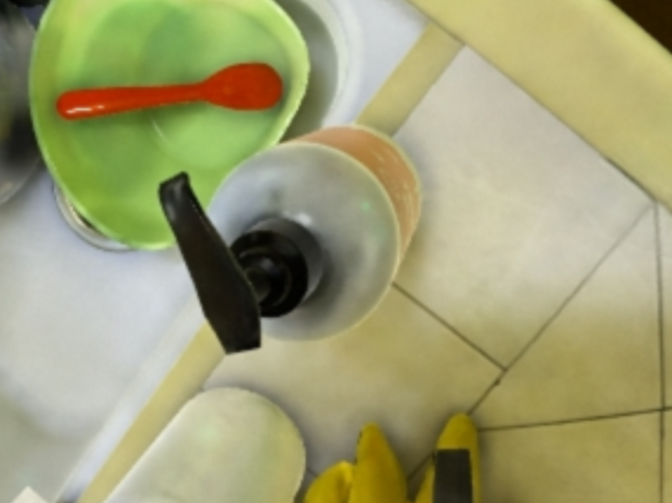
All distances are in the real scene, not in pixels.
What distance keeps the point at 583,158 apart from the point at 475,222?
2.28 inches

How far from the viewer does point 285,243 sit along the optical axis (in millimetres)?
214

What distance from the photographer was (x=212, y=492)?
0.30 meters

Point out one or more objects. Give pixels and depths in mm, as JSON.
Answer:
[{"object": "pump bottle", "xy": [372, 205], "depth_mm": 237}]

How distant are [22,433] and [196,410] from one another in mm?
318

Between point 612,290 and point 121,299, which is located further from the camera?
point 121,299

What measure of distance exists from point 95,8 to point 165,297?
223 millimetres

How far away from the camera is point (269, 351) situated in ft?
1.26

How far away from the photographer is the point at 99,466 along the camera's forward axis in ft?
1.48

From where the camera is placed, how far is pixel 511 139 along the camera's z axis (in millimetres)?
339

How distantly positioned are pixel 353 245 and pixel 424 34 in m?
0.15

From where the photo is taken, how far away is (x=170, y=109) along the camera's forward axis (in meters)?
0.55

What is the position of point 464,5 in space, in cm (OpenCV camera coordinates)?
(5.6, -10.8, 32.5)

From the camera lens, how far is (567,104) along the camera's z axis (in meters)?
0.33

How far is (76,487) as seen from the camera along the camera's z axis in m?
0.46

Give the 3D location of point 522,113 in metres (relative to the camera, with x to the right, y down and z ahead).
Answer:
(0.084, -0.062, 0.335)
